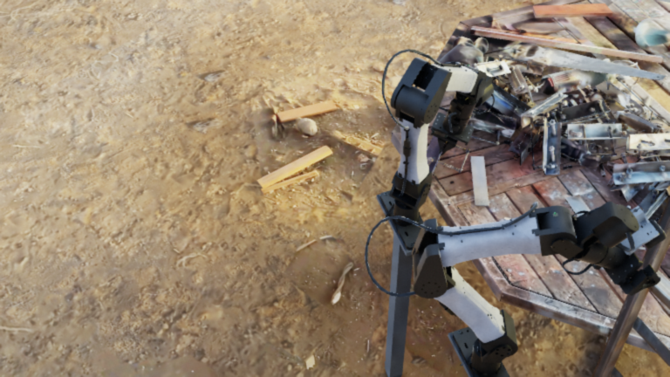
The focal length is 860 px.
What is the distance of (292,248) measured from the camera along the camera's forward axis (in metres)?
3.048

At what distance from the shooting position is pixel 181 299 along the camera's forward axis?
2.879m

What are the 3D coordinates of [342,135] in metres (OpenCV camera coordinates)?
(0.030, -0.211, 3.445)

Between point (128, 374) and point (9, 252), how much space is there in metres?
0.712

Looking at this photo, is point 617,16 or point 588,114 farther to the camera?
point 617,16

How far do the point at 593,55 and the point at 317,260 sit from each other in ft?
3.748

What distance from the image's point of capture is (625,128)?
241.5 centimetres

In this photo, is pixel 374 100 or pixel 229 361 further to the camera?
pixel 374 100

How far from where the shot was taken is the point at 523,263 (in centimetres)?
208.8

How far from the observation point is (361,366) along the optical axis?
270.2cm

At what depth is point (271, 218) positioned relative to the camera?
315.0 cm

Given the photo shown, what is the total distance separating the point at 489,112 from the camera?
240.1 cm

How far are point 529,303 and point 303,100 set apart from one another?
1.848 metres

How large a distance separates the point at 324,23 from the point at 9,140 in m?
1.499

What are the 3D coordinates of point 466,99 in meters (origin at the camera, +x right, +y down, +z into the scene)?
(0.323, -0.220, 2.123)

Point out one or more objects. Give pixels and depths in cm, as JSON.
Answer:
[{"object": "grey hand saw", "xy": [523, 51], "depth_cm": 268.2}, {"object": "loose steel bracket", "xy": [645, 139], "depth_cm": 223.5}, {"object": "long narrow strip", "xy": [560, 44], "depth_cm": 270.1}]

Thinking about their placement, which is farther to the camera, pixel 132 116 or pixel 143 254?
pixel 132 116

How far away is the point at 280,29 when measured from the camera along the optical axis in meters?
4.008
